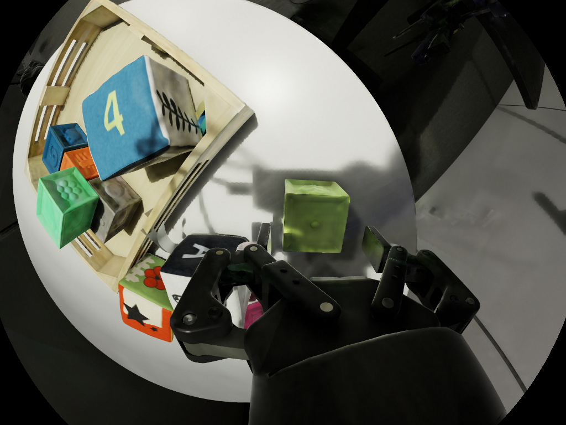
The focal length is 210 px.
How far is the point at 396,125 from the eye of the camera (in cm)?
85.8

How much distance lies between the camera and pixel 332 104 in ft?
0.608

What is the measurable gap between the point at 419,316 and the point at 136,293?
25.1 cm

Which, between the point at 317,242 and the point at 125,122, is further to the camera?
the point at 317,242

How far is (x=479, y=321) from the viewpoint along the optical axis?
37.1 centimetres

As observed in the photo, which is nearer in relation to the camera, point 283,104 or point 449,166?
point 283,104

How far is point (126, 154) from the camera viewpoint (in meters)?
0.120

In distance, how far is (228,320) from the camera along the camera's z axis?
2.61 inches

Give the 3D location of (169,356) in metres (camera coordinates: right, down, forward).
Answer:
(-0.269, 0.340, 0.359)

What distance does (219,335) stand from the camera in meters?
0.065

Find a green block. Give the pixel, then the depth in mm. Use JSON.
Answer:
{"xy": [59, 191], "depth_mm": 115}

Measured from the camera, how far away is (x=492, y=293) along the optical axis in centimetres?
38.3

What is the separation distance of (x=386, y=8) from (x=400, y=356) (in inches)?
52.56

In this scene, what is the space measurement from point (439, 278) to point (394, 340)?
85 mm

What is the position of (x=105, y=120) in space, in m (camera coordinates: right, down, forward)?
(-0.136, -0.070, 0.107)

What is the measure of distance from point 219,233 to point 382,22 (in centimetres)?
121.0

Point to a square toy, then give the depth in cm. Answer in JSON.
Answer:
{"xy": [128, 118], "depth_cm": 10.9}

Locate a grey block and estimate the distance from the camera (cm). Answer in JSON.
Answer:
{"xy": [116, 192], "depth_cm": 18.3}

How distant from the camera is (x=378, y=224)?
0.233 m

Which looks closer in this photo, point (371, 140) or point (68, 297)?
point (371, 140)
